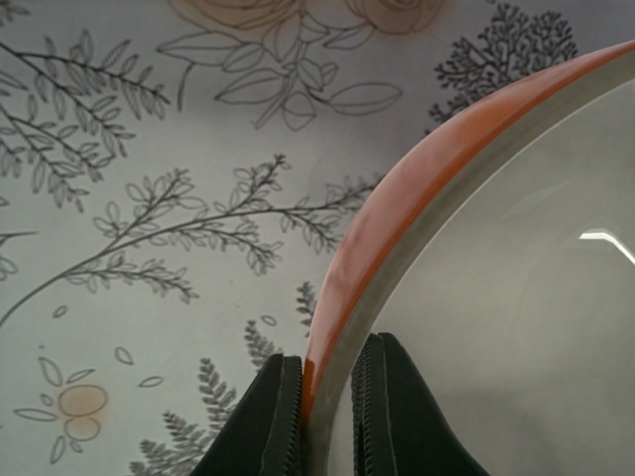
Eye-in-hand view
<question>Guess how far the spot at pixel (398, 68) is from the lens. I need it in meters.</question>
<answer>about 0.149 m</answer>
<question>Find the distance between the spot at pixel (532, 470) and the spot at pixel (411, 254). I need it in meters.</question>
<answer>about 0.096 m</answer>
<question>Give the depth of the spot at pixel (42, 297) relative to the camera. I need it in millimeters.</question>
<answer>about 145 mm</answer>
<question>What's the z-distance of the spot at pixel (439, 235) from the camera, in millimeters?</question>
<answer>about 121 mm</answer>
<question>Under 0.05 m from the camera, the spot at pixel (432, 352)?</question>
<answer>no</answer>
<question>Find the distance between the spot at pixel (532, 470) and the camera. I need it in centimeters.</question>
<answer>about 13.3 cm</answer>
